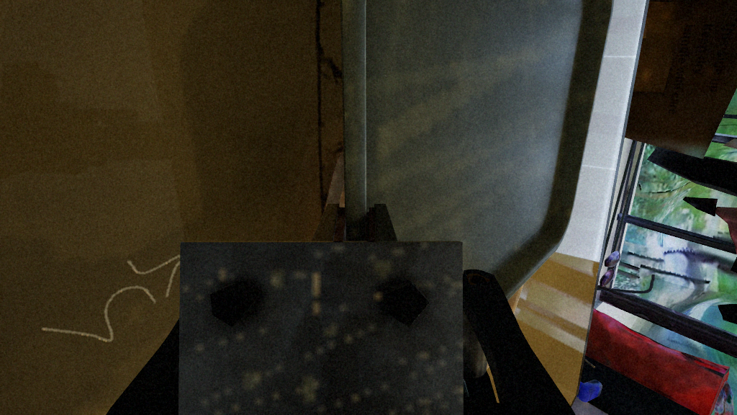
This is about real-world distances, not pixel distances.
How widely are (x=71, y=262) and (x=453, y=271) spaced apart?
0.209 meters

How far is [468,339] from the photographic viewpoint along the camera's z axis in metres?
0.105

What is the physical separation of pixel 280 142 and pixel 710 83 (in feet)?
6.147

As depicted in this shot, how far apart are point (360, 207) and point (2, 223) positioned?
0.147 meters

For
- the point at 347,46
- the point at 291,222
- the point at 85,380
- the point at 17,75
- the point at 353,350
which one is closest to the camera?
the point at 353,350

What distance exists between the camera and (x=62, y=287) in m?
0.193

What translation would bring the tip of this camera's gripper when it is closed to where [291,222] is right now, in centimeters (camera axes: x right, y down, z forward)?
(-4.4, 0.0, 10.2)

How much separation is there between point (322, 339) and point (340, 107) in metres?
0.238

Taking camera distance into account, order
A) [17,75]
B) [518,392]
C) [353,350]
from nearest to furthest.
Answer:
[353,350]
[518,392]
[17,75]

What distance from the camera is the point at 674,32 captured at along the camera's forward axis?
153.7 cm

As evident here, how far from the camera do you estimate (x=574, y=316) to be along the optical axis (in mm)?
692

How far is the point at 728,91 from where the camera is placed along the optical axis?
1.518 metres

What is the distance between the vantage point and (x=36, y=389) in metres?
0.198

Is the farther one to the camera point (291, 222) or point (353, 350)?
point (291, 222)

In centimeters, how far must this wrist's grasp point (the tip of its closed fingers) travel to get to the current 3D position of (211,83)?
11.2

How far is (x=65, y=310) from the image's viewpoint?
0.196 metres

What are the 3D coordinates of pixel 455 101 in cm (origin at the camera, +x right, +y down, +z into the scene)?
(4.5, -5.5, 22.0)

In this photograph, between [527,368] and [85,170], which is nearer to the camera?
[527,368]

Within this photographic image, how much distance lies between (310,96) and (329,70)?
0.065 ft

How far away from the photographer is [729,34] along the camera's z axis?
1439 millimetres

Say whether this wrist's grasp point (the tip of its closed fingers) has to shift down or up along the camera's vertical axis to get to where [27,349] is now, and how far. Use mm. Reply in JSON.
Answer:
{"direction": "down", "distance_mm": 54}

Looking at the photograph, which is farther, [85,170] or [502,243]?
[502,243]

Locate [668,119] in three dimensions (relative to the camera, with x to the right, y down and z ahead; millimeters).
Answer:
(1191, -347, 1684)

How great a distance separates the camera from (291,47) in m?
0.233

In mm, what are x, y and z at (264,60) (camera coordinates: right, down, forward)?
(-55, -78, 225)

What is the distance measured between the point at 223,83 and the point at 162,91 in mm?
30

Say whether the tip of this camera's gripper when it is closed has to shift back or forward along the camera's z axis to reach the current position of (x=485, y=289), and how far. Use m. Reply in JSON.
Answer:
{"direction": "back", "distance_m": 0.064}
